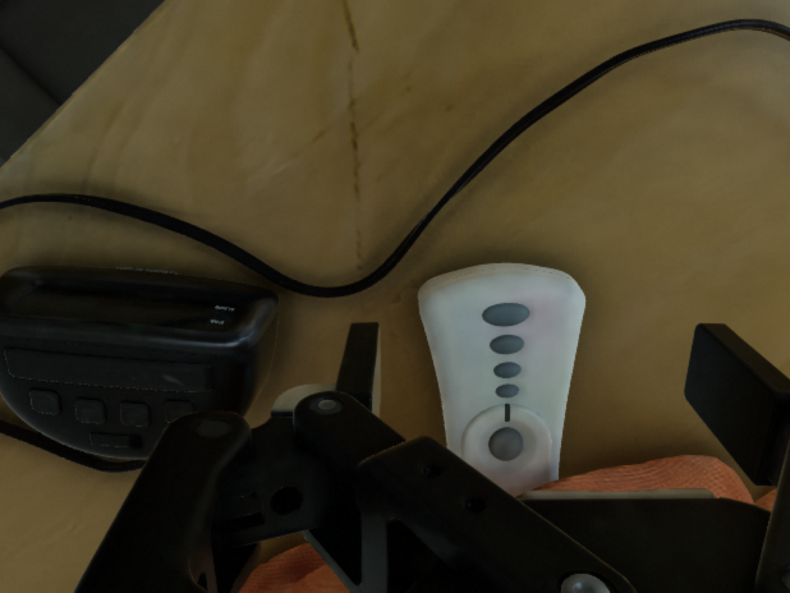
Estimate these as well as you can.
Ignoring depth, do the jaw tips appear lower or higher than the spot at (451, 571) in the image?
higher
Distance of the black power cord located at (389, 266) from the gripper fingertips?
0.089 metres
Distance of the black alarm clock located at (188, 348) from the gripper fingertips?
0.118 metres
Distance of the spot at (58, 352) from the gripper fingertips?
0.159 metres
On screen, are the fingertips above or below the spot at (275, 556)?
above
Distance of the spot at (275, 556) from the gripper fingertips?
0.193 metres
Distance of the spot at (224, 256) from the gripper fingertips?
0.137 metres
